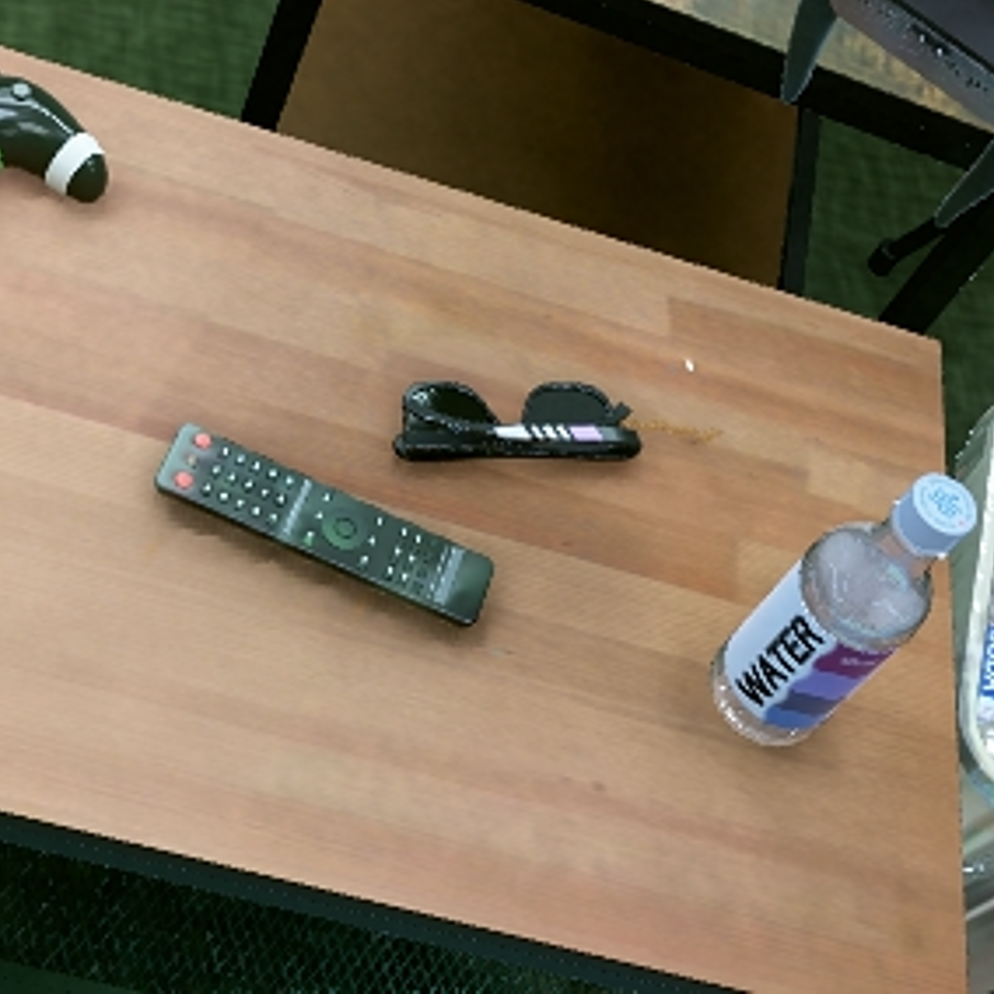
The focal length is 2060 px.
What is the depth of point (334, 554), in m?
1.040
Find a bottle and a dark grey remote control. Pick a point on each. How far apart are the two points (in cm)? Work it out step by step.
Bottle: at (890, 589), depth ≈ 96.6 cm
Dark grey remote control: at (442, 586), depth ≈ 104.8 cm
Difference across the image ≈ 21.1 cm
Depth difference = 104.8 - 96.6 = 8.2 cm
Straight-line distance = sqrt(difference across the image^2 + depth difference^2) = sqrt(21.1^2 + 8.2^2) = 22.6 cm
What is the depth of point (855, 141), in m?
2.067
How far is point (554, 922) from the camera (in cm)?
98.9
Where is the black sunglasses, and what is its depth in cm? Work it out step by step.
Pixel: (600, 428)
Edge pixels: (402, 421), (623, 421)
Span in the image = 623 - 402 = 221 px
True span ≈ 12.5 cm
Distance from the camera = focal length * true span / span in the image = 2060 * 12.5 / 221 = 116.5 cm
